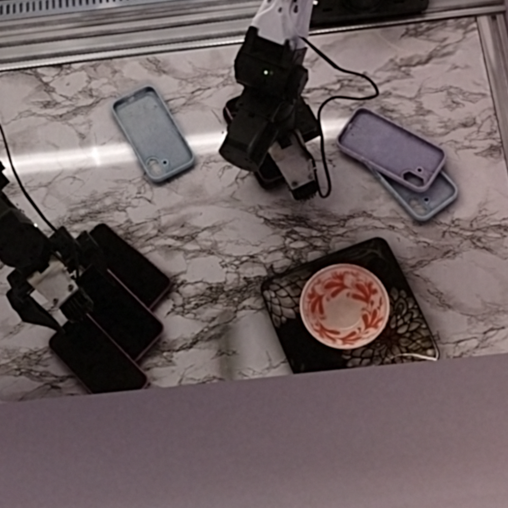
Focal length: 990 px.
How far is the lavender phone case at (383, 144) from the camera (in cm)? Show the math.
Actual size ≈ 15.4 cm
Edge pixels: (345, 123), (437, 174)
Apparent size = sqrt((437 - 345)^2 + (174 - 123)^2) = 105 px
Depth = focal length * actual size / apparent size = 990 * 15.4 / 105 = 145.2 cm
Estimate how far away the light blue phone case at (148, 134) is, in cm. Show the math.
Actual size ≈ 7.6 cm
Edge pixels: (130, 145), (174, 120)
Apparent size = sqrt((174 - 130)^2 + (145 - 120)^2) = 51 px
Depth = focal length * actual size / apparent size = 990 * 7.6 / 51 = 147.5 cm
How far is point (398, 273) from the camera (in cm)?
136.5
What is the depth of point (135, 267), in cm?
141.0
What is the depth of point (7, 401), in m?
1.368
